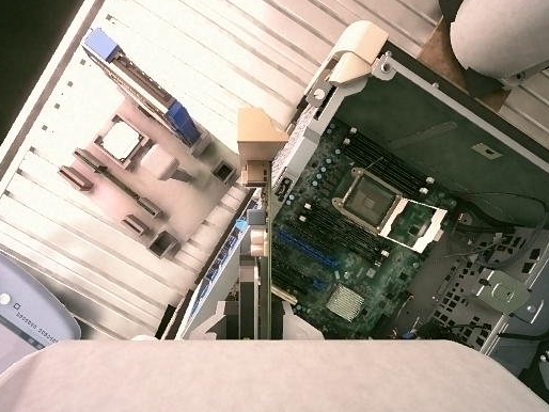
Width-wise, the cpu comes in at 4.5cm.
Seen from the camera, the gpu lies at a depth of 8.5cm.
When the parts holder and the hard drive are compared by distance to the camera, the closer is the hard drive.
